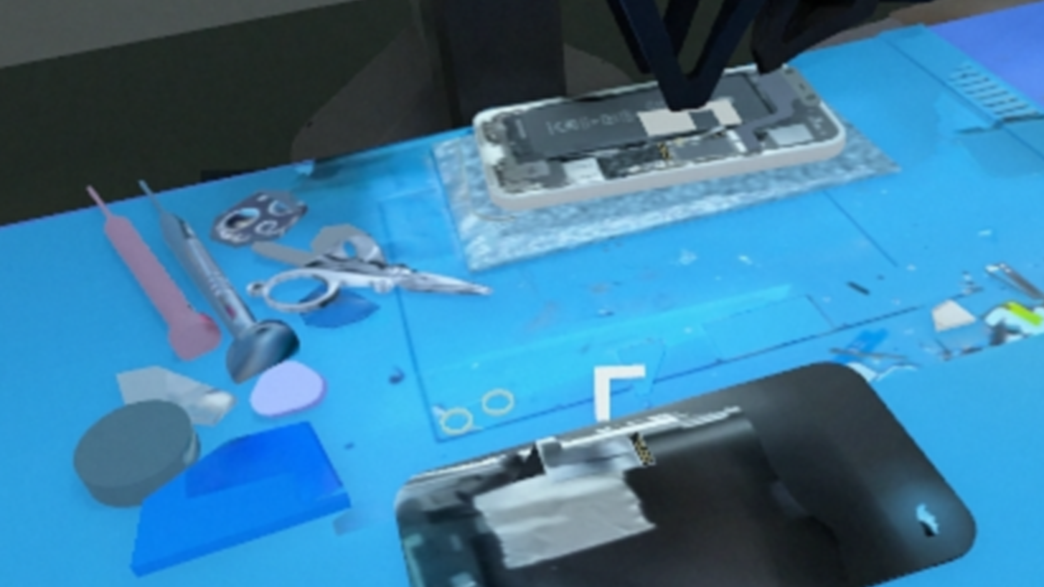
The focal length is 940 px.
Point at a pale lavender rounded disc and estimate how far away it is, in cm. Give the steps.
Position in the image: (298, 390)
Endpoints: (249, 399), (318, 376)
Span in the image = √((318 − 249)² + (399 − 376)²) = 73 px
True span ≈ 2.2 cm
Depth = focal length × true span ÷ span in the image = 940 × 2.2 ÷ 73 = 28.3 cm
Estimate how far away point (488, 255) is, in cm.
34.3
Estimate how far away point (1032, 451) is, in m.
0.262
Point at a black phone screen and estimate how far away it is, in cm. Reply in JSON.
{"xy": [636, 565], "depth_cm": 24.1}
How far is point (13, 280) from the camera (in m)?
0.359
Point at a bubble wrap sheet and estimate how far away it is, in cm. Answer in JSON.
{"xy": [488, 222], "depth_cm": 35.9}
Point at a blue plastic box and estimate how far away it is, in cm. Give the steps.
Position in the image: (179, 519)
Endpoints: (137, 524), (329, 460)
Span in the image = √((329 − 137)² + (524 − 460)²) = 202 px
True span ≈ 5.5 cm
Depth = focal length × true span ÷ span in the image = 940 × 5.5 ÷ 202 = 25.6 cm
